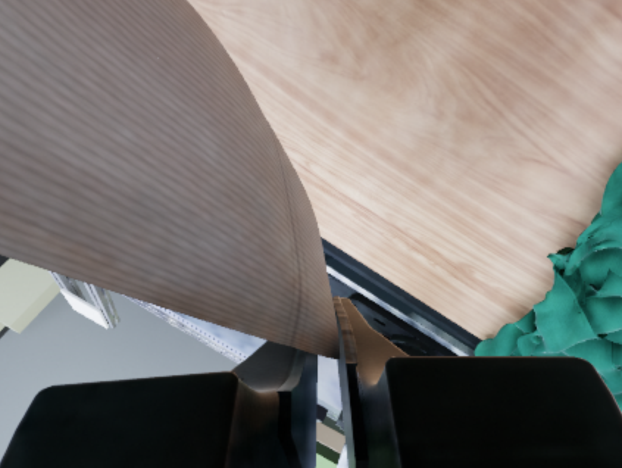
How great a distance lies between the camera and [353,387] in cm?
8.0

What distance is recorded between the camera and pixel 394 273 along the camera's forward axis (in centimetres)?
36.6

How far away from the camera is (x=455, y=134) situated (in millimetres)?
240

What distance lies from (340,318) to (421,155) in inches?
6.86

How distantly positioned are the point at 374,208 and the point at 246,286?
257 millimetres

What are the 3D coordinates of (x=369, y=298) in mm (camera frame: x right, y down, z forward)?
(65, 76, 417)

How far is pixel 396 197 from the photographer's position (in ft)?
0.97

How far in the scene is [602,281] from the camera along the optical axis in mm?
245

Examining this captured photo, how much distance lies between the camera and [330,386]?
708 millimetres

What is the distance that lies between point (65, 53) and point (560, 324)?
306 mm

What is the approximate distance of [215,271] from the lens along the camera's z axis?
63mm

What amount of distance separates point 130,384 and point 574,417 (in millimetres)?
43

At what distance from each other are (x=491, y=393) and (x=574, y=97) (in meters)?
0.21

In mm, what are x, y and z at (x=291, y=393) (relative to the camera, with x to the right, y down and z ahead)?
(-3, 27, 60)

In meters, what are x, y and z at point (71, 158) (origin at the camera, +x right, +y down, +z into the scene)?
(-0.031, -0.009, 0.050)

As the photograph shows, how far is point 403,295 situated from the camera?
1.341ft

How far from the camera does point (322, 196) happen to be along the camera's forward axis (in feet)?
1.09
